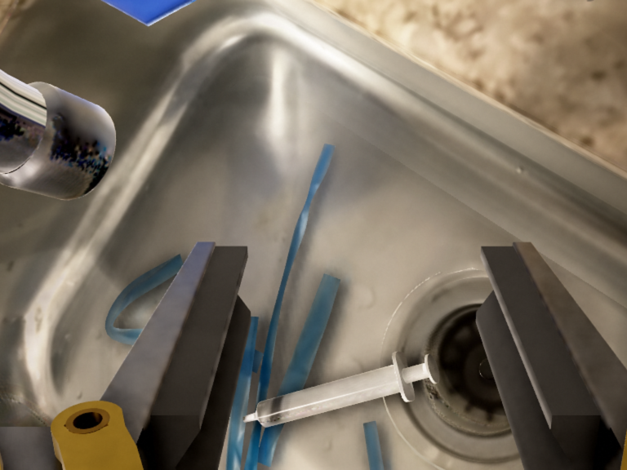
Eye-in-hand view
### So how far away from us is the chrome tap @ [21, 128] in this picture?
roughly 12.9 centimeters

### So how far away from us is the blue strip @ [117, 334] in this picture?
roughly 52.1 centimeters

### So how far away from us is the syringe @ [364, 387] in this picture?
roughly 42.3 centimeters

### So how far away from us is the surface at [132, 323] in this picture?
roughly 53.2 centimeters

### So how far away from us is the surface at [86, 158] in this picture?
roughly 14.0 centimeters

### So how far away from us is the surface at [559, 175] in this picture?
roughly 38.1 centimeters

